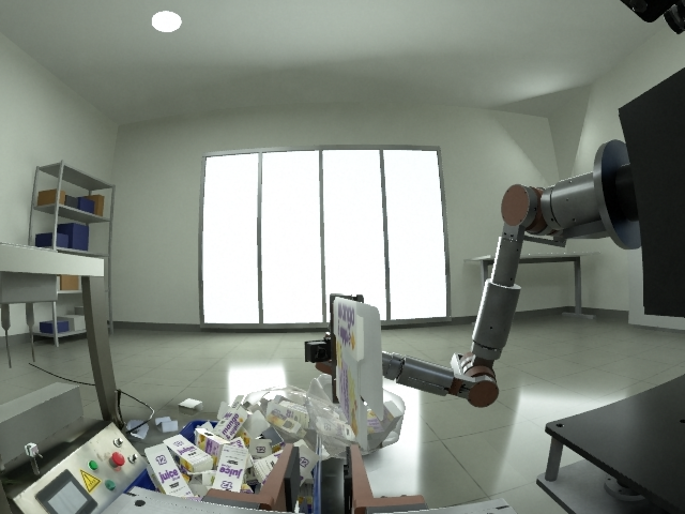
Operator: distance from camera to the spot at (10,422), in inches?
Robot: 17.1 inches
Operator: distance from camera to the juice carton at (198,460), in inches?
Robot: 28.5 inches
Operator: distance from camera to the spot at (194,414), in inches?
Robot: 53.5 inches
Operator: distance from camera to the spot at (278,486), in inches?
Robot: 5.0 inches
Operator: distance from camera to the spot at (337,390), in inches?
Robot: 12.8 inches
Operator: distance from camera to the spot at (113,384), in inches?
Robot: 31.4 inches
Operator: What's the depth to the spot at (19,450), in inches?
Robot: 17.2 inches
